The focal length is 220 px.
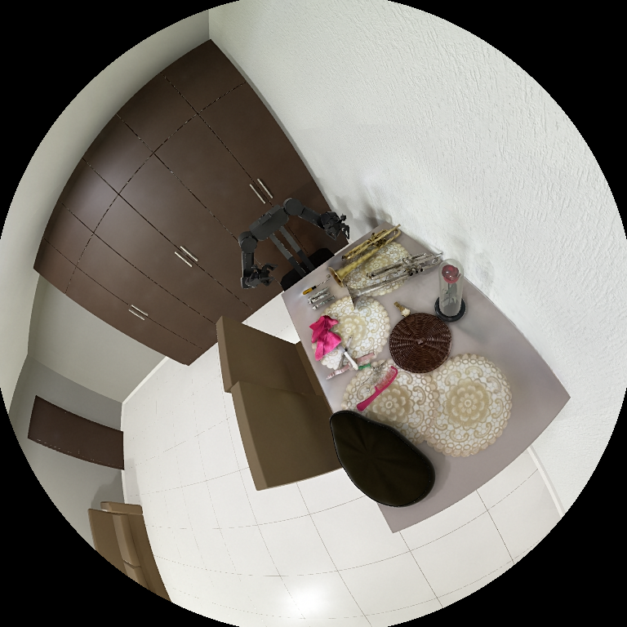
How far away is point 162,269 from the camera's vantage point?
1.758 meters

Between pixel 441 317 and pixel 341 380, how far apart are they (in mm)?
469

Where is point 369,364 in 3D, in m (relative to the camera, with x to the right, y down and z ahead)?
(0.219, 0.200, 0.835)

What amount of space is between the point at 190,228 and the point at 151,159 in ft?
2.376

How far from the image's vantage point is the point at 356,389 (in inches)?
31.93

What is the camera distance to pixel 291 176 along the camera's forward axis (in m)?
1.674

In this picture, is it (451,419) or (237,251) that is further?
(237,251)

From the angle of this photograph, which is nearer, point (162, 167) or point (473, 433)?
point (473, 433)

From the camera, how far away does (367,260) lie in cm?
111.7

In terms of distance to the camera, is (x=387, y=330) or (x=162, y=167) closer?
(x=387, y=330)

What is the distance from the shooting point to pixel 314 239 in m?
2.209

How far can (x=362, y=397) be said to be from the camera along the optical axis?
0.785 meters

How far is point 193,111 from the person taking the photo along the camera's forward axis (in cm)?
98.2

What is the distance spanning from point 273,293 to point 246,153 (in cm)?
153.4

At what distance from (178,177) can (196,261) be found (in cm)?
81.6

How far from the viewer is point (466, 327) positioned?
71.0 cm

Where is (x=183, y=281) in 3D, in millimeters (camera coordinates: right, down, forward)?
(-1296, -321, 1934)
